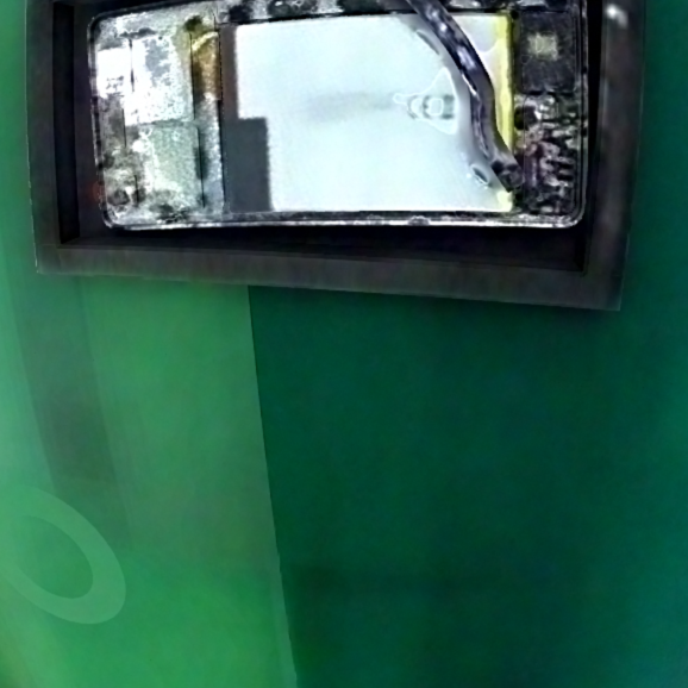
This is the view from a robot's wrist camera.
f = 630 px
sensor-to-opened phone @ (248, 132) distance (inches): 7.2
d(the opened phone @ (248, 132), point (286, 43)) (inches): 1.2
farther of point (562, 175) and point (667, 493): point (667, 493)
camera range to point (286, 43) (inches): 6.8
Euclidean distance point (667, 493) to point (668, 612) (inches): 2.7
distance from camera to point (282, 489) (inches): 9.8
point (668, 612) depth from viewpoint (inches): 9.5
